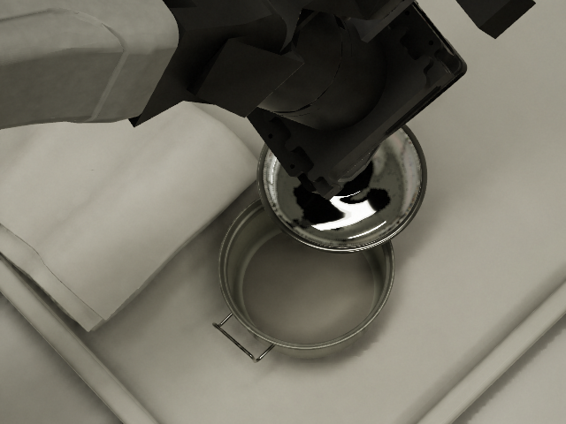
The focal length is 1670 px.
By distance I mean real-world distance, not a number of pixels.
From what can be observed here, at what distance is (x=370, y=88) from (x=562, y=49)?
267mm

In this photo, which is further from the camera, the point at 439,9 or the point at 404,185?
the point at 439,9

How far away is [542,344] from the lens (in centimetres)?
95.6

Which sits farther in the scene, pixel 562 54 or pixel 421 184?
pixel 562 54

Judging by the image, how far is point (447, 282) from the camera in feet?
3.172

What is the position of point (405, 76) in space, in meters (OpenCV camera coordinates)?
(0.059, -0.065, 0.803)

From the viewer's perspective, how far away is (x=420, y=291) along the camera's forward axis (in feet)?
3.167

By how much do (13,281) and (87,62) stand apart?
0.360 m

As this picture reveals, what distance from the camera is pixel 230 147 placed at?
0.986 metres

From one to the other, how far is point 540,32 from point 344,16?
328 mm

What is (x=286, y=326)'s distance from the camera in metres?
0.960

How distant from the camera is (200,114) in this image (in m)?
0.998

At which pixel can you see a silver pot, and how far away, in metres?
[279,307], 0.965 metres

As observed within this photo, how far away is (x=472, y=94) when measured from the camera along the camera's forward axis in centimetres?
101.3

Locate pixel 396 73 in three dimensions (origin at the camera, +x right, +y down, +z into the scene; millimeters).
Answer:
(55, -67, 805)

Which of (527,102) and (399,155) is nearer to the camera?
(399,155)

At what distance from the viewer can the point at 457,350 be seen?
3.120 ft

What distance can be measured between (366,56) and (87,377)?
26.6 cm
